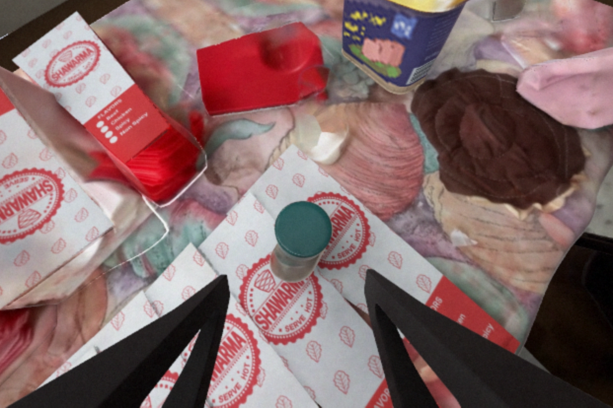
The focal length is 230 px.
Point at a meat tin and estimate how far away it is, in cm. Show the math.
Location: (392, 37)
Edge pixels: (341, 33), (441, 50)
Span in pixels = √((441 − 341)² + (50 − 33)²) = 101 px
Actual span ≈ 11.3 cm
Distance from the camera = focal length × actual span ÷ span in pixels = 230 × 11.3 ÷ 101 = 25.7 cm
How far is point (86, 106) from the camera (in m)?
0.25
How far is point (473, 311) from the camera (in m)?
0.20
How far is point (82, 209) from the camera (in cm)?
21.7
